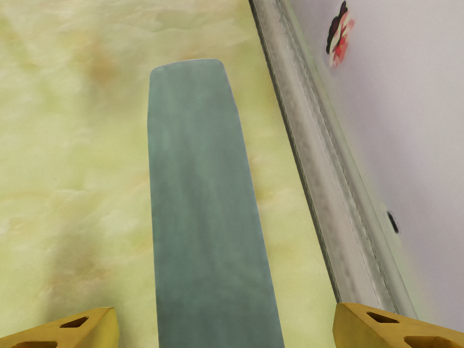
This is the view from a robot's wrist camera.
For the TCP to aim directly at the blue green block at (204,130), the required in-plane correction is 0.7 cm to the left and 5.5 cm up.
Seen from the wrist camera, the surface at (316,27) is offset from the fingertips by 9.5 cm to the right.
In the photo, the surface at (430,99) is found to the right of the gripper.
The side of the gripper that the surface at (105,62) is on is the left.
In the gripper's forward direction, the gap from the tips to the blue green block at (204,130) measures 2.1 cm.
